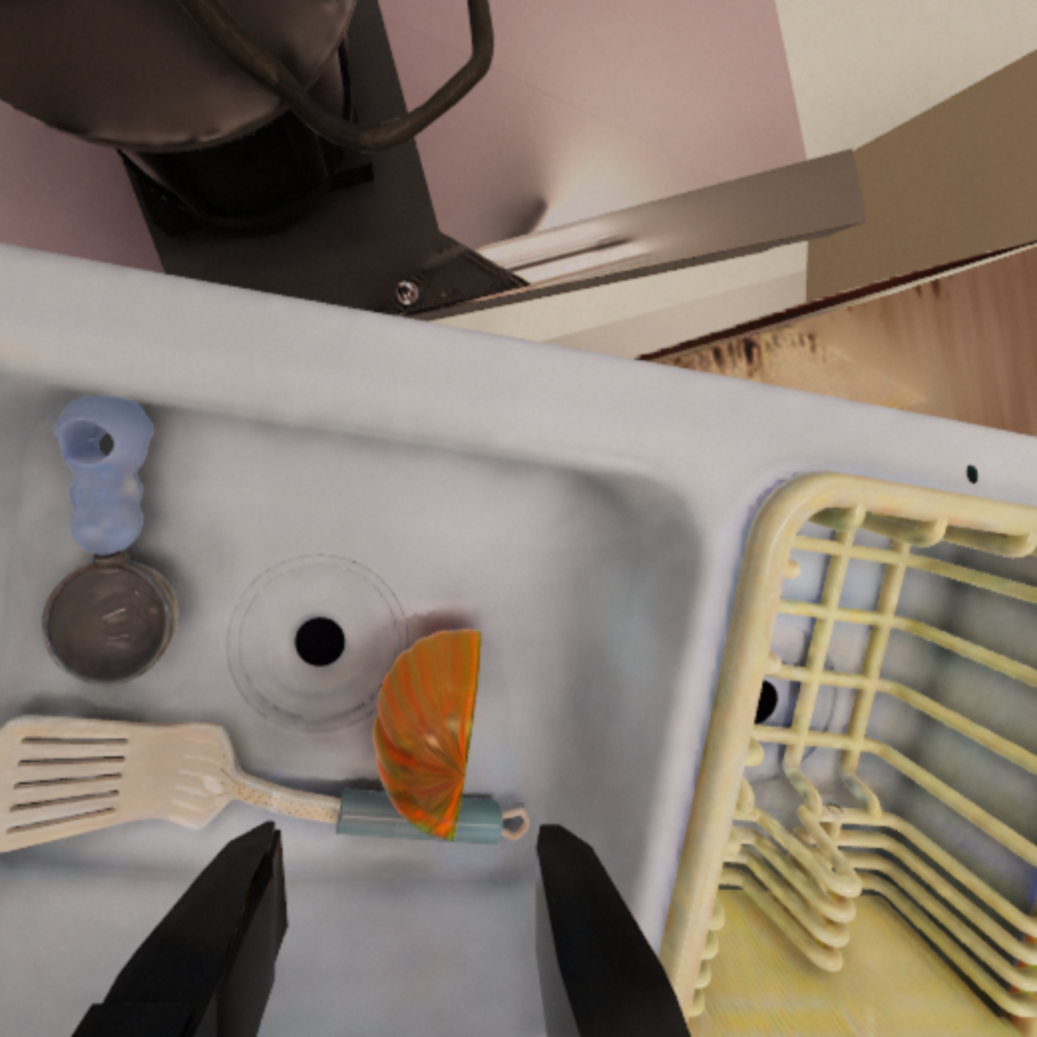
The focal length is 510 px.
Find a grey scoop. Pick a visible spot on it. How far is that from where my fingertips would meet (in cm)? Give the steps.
Where the fingertips would meet: pixel (412, 874), depth ≈ 11.0 cm
Grey scoop: pixel (88, 635), depth ≈ 16.7 cm
Forward = object depth − fingertip depth = 16.7 − 11.0 = 5.7 cm
Right of the fingertips ≈ -11.1 cm
Down from the fingertips ≈ -3.1 cm
Straight-line distance = √(forward² + right² + down²) = √(5.7² + (-11.1)² + (-3.1)²) = 12.9 cm
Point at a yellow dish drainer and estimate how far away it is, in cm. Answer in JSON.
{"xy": [858, 1016], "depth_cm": 15.2}
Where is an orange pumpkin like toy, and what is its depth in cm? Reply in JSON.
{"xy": [430, 703], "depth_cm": 14.8}
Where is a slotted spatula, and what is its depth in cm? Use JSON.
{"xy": [152, 785], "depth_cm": 17.9}
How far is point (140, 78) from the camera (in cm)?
11.8
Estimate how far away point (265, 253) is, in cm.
21.5
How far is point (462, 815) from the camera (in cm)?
18.5
